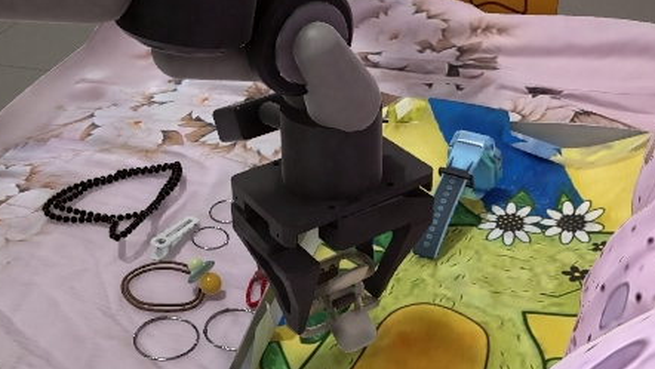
camera depth of the flower hair tie @ x=212, y=286:
65 centimetres.
estimated 3D distance, the white hair clip @ x=157, y=255 to the flower hair tie @ x=212, y=286:
7 centimetres.
dist the dark bead necklace @ x=171, y=183 to the blue watch @ x=467, y=169:
25 centimetres.
distance from the spot at x=74, y=218 to the spot at x=325, y=313:
24 centimetres.
the white hair clip @ x=157, y=255 minus the spot at x=97, y=8 depth:
33 centimetres.
measured depth of the dark bead necklace @ x=171, y=183:
76 centimetres.
camera range to the blue watch @ x=467, y=169:
70 centimetres.
